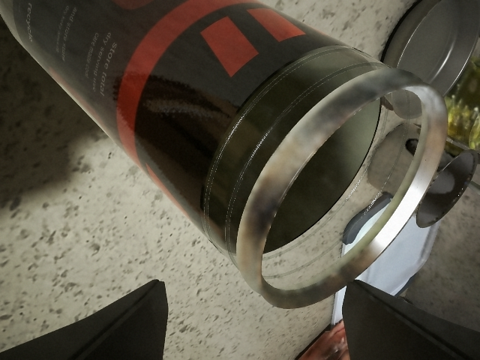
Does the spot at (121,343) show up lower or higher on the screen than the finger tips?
In the camera image, the spot at (121,343) appears lower than the finger tips.

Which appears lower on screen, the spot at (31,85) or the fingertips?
In the photo, the fingertips appear lower than the spot at (31,85).

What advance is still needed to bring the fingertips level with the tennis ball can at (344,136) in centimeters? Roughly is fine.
Approx. 8cm.

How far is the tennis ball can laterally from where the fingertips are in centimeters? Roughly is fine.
Roughly 3cm right for the tennis ball can.

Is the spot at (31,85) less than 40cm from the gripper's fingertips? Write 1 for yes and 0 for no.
1

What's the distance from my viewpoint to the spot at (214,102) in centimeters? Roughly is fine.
Roughly 13cm.

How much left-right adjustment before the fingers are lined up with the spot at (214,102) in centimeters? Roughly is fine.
1cm left, approximately.

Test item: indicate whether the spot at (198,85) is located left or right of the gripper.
Left, no doubt.

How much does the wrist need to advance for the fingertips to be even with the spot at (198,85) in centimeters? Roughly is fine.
Still 5cm.

